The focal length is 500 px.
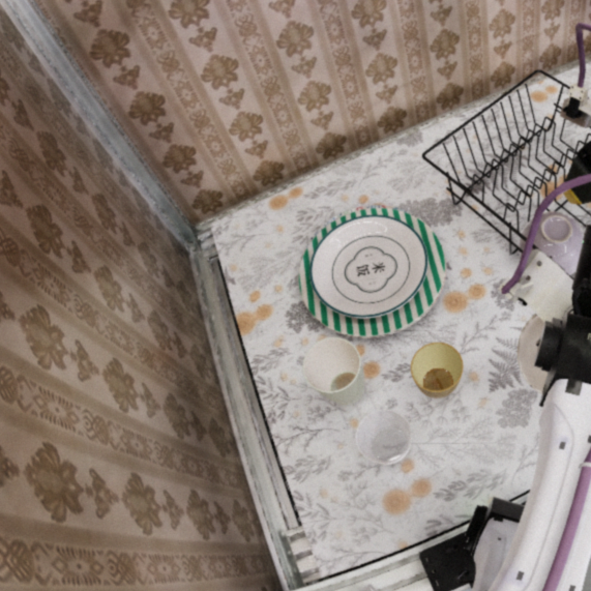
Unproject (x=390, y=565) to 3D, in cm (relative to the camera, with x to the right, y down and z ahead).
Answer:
(13.2, 39.3, 64.4)

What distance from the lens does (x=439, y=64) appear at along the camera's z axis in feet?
2.952

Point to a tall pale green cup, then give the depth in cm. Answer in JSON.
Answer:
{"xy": [338, 377], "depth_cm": 78.7}

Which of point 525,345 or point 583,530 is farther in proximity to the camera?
point 525,345

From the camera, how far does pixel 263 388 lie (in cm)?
81.9

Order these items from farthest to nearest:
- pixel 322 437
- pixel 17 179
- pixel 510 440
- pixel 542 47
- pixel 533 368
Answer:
pixel 542 47 → pixel 322 437 → pixel 510 440 → pixel 533 368 → pixel 17 179

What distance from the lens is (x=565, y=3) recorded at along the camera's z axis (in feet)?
2.745

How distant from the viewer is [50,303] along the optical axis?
469mm

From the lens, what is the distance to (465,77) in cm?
94.3

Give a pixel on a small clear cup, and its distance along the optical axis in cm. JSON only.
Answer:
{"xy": [385, 426], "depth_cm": 72.3}

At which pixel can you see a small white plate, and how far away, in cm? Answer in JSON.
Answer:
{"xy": [388, 272], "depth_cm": 82.2}

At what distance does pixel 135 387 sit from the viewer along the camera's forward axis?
0.583m

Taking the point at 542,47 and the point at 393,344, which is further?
the point at 542,47

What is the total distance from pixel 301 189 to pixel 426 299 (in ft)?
1.189

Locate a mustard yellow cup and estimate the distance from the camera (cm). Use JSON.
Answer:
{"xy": [440, 374], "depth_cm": 74.1}

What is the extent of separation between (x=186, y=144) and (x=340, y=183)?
0.310 meters

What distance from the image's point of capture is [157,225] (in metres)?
0.932

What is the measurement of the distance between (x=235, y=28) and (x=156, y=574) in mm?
765

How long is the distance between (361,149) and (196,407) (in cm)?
62.9

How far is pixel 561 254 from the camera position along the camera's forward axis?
2.265ft

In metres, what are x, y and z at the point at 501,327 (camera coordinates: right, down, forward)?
(0.325, 0.056, 0.748)
